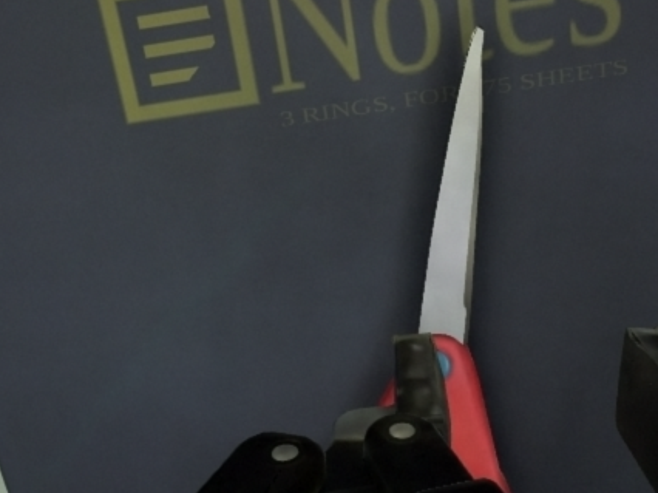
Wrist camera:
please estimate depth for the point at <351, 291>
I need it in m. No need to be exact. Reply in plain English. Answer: In this image, the depth of the point at <351, 291> is roughly 0.23 m.
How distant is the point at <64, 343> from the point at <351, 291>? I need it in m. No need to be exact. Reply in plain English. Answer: A straight line from the point at <351, 291> to the point at <64, 343> would be 0.09 m long.
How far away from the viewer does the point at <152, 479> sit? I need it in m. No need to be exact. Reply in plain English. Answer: The point at <152, 479> is at a depth of 0.25 m.
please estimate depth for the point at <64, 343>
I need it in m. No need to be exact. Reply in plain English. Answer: The estimated depth of the point at <64, 343> from the camera is 0.24 m.
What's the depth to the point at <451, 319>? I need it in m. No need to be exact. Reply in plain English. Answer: The point at <451, 319> appears at a camera distance of 0.22 m.
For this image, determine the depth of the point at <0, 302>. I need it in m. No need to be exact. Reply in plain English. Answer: In this image, the depth of the point at <0, 302> is roughly 0.23 m.
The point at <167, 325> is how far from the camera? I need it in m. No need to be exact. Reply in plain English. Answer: In this image, the depth of the point at <167, 325> is roughly 0.23 m.
